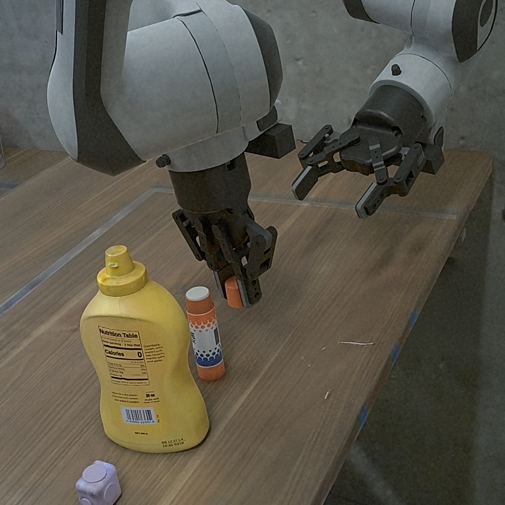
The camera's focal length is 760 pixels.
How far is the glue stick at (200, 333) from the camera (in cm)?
73.3
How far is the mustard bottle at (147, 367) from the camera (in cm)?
66.8
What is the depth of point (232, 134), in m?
0.690
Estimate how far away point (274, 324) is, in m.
0.840
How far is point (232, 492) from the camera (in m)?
0.629
